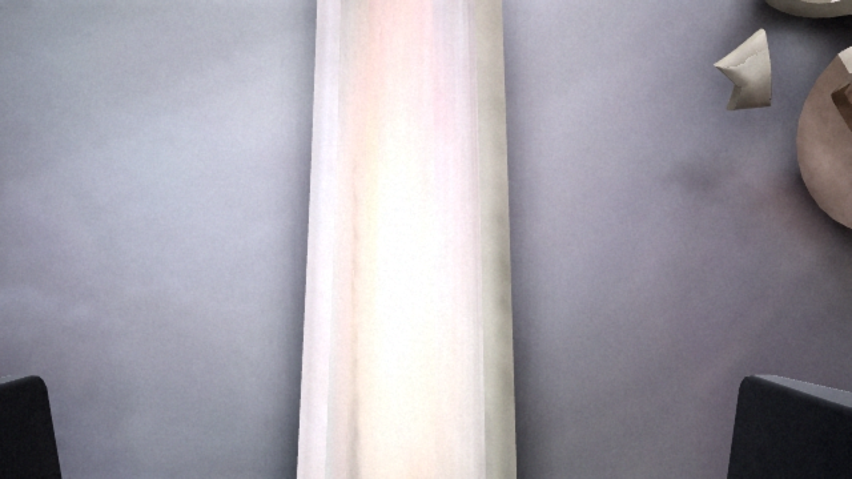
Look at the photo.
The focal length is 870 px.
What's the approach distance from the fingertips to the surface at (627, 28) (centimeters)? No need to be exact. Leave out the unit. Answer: 9
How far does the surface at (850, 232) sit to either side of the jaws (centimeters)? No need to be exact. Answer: right 7
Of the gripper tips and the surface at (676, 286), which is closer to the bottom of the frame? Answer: the gripper tips
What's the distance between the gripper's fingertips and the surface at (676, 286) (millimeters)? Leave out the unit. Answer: 79
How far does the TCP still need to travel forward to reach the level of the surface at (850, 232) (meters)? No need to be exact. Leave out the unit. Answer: 0.07
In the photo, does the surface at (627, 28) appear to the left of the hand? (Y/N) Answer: N
